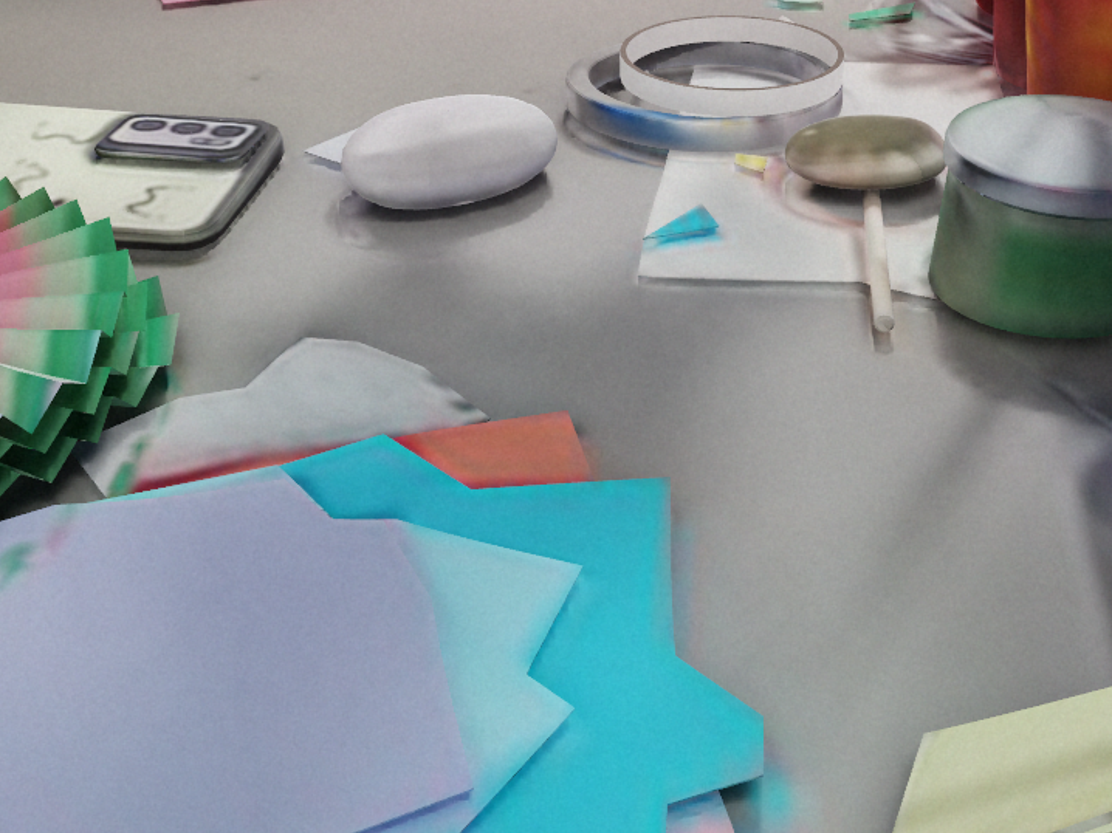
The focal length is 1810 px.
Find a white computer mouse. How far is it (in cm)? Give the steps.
Position in the image: (451, 163)
Opposite edges: (342, 169), (557, 133)
Size in pixels = sqrt((557 - 342)**2 + (169 - 133)**2) = 218 px
Real size ~ 6.4 cm
Distance from the camera = focal length * real size / size in pixels = 1810 * 6.4 / 218 = 53.1 cm
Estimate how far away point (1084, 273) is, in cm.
45.1
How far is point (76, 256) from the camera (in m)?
0.434
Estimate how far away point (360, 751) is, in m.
0.302
